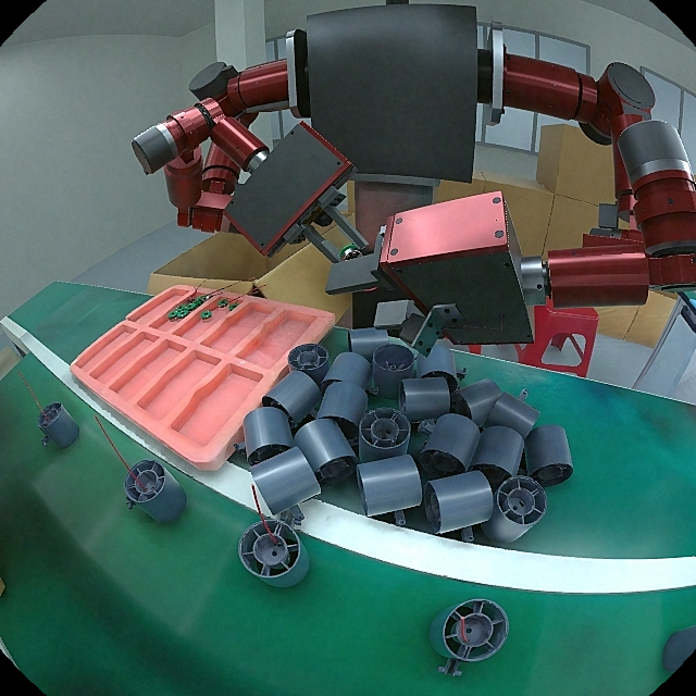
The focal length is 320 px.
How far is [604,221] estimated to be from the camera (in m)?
0.34

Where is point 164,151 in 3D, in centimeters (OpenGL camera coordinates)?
(-22.3, 23.9, -28.9)

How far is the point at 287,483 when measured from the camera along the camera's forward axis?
10.45 inches

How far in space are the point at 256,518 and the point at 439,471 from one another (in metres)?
0.20

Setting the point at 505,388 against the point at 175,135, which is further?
the point at 505,388

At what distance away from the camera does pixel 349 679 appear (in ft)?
0.53

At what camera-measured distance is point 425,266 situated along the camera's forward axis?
189mm

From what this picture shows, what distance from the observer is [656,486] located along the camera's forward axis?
25.1cm

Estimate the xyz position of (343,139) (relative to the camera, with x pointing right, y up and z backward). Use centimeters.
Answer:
(-0.8, 36.0, -46.7)

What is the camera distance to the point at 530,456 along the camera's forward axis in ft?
0.97

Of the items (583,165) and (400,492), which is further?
(583,165)

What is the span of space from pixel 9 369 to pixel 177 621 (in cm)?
103.8

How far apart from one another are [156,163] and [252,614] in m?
0.50

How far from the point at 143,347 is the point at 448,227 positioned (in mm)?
556

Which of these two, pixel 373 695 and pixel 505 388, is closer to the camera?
pixel 373 695

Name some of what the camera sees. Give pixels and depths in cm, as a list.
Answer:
- white rail (355,526): 27.6 cm
- pink tray (170,392): 41.3 cm
- grey fan housing (444,516): 24.1 cm

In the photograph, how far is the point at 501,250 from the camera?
154 mm

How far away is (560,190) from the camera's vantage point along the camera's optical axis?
1.26 metres
